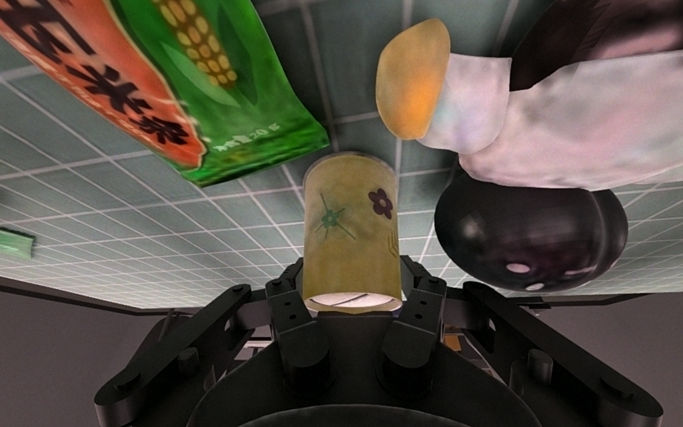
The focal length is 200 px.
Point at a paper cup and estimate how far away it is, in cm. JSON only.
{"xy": [356, 271], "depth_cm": 8.7}
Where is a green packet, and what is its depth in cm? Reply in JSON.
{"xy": [7, 238], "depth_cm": 21.7}
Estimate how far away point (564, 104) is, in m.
0.063
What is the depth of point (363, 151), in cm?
12.7
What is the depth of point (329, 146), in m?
0.124
